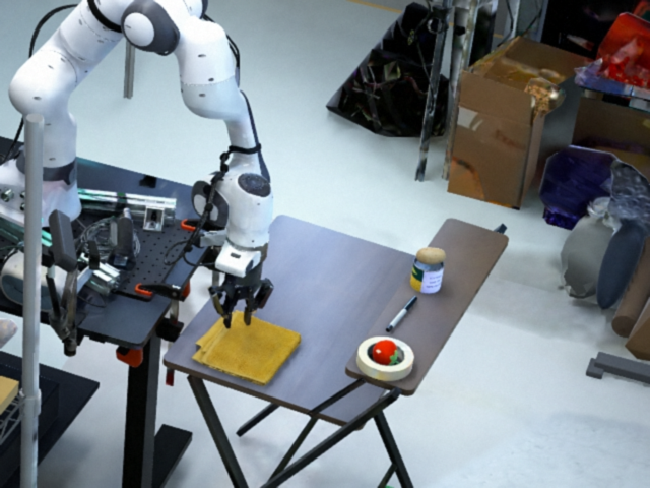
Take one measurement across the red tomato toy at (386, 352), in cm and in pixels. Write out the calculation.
Real size ≈ 4.8 cm
Opposite edges: (372, 354), (397, 351)
Apparent size = √((397 - 372)² + (354 - 351)²) = 25 px
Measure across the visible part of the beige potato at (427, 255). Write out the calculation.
Real size ≈ 6.1 cm
Opposite edges: (416, 254), (445, 258)
Apparent size = √((445 - 416)² + (258 - 254)²) = 29 px
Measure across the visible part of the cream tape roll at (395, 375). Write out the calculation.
Real size ≈ 11.0 cm
Opposite edges: (357, 353), (412, 364)
Apparent size = √((412 - 357)² + (364 - 353)²) = 56 px
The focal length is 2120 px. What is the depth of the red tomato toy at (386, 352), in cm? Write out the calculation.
Depth = focal length · real size / apparent size = 2120 · 4.8 / 25 = 407.0 cm
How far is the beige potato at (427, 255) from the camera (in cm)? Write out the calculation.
Depth = focal length · real size / apparent size = 2120 · 6.1 / 29 = 445.9 cm
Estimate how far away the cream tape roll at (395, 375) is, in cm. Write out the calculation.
Depth = focal length · real size / apparent size = 2120 · 11.0 / 56 = 416.4 cm
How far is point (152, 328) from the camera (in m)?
4.36
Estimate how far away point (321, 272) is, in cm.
469.5
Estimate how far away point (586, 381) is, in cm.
562.3
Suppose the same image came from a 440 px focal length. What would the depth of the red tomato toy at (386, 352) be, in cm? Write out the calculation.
Depth = focal length · real size / apparent size = 440 · 4.8 / 25 = 84.5 cm
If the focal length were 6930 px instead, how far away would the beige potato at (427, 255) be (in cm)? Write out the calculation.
Depth = focal length · real size / apparent size = 6930 · 6.1 / 29 = 1457.7 cm
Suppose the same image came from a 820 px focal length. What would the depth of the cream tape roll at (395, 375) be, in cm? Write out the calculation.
Depth = focal length · real size / apparent size = 820 · 11.0 / 56 = 161.1 cm
